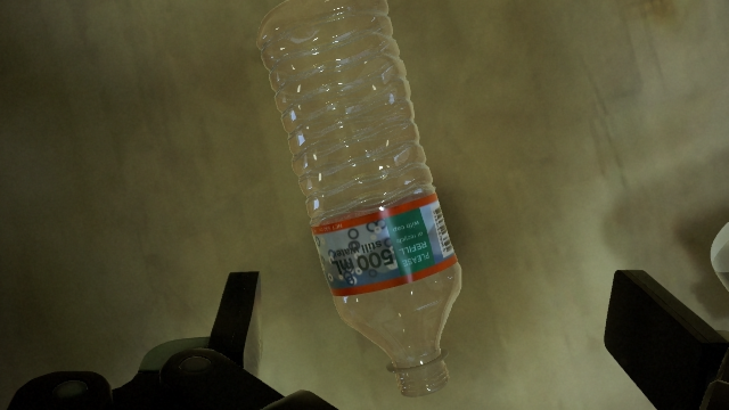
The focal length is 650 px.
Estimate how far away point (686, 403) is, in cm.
12.9
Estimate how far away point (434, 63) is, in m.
0.338
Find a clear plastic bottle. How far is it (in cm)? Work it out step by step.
Position in the image: (406, 279)
Endpoints: (307, 211), (431, 176)
Apparent size = √((431 - 307)² + (211 - 176)²) = 129 px
True size ≈ 6.0 cm
Distance = focal length × true size / apparent size = 650 × 6.0 / 129 = 30.2 cm
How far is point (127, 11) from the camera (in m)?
0.384
